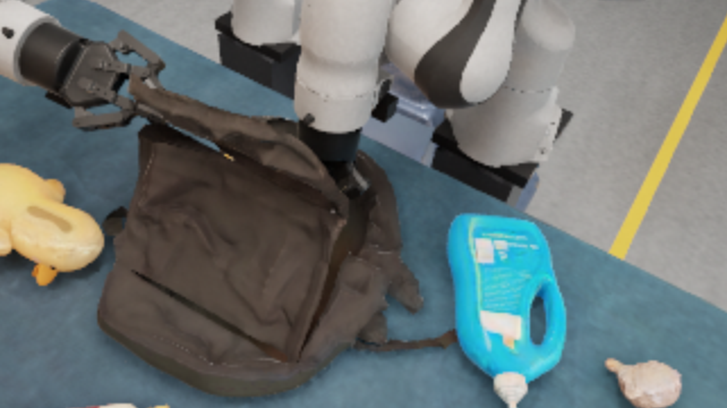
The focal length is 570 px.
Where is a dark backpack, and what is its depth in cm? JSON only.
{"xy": [204, 304], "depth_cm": 71.0}
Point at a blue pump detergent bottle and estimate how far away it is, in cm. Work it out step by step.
Location: (494, 318)
Endpoints: (455, 302), (559, 290)
Apparent span = √((559 − 455)² + (302 − 290)²) = 105 px
Physical span ≈ 13.6 cm
Depth = focal length × physical span / apparent span = 570 × 13.6 / 105 = 73.8 cm
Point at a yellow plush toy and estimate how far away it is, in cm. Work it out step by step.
Location: (26, 221)
Endpoints: (6, 253), (38, 177)
Apparent span = √((38 − 6)² + (253 − 177)²) = 82 px
Physical span ≈ 10.4 cm
Depth = focal length × physical span / apparent span = 570 × 10.4 / 82 = 72.3 cm
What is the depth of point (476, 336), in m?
0.668
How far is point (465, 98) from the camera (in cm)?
54.8
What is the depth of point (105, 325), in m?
0.666
